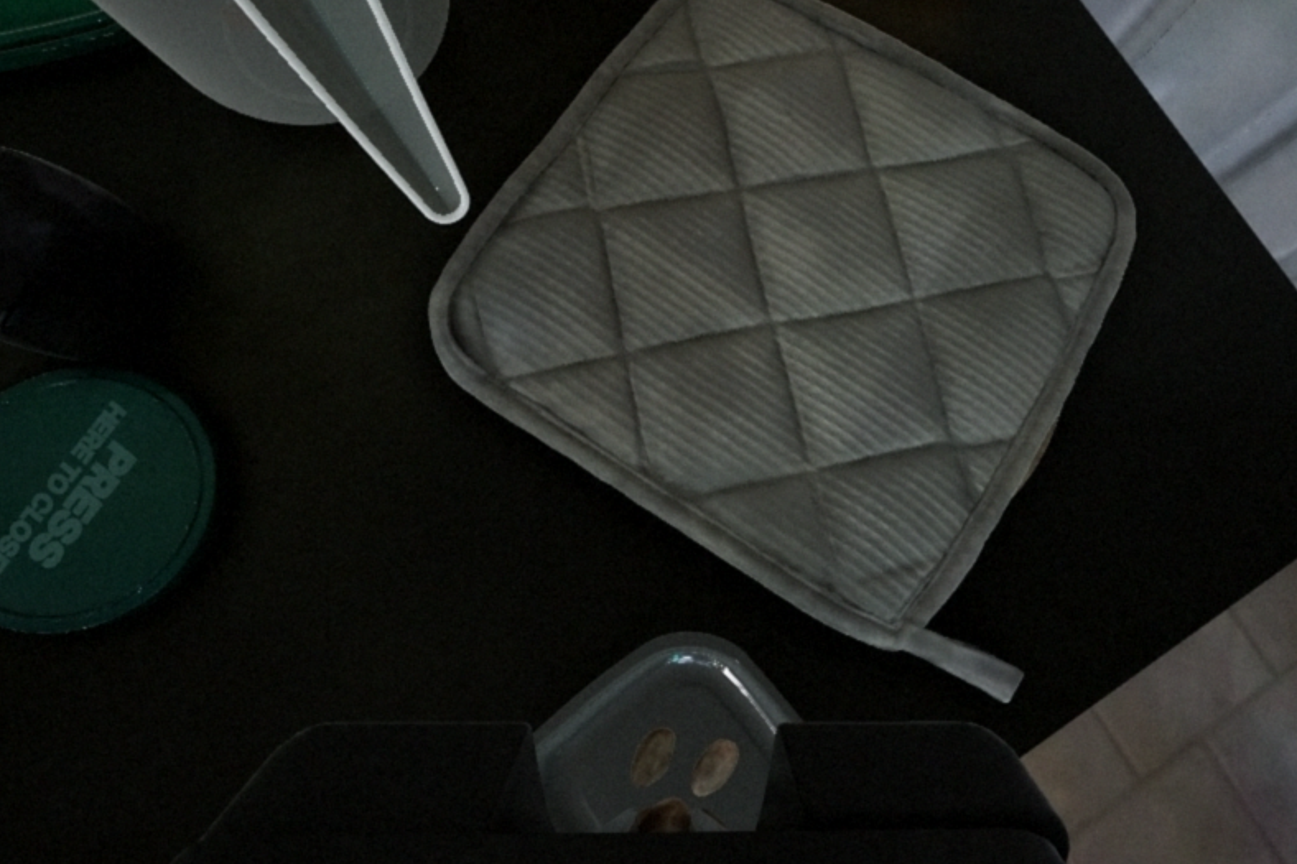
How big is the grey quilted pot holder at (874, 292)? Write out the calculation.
True size ≈ 20.9 cm
Opposite edges: (545, 138), (1043, 440)
Size in the image = √((1043 - 545)² + (440 - 138)²) = 582 px
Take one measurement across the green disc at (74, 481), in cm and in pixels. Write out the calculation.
True size ≈ 8.7 cm
Opposite edges: (74, 367), (74, 631)
Size in the image = 631 - 367 = 264 px
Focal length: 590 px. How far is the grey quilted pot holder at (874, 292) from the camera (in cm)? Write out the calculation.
Depth = focal length · true size / size in the image = 590 · 20.9 / 582 = 21.2 cm
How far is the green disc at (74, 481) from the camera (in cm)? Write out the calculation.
Depth = focal length · true size / size in the image = 590 · 8.7 / 264 = 19.4 cm
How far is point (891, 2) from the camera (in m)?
0.256
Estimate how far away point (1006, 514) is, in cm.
22.2
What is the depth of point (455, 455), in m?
0.210
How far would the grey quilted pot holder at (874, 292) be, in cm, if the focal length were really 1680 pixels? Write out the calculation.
Depth = focal length · true size / size in the image = 1680 · 20.9 / 582 = 60.3 cm
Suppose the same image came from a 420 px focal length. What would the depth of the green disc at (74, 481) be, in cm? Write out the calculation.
Depth = focal length · true size / size in the image = 420 · 8.7 / 264 = 13.8 cm
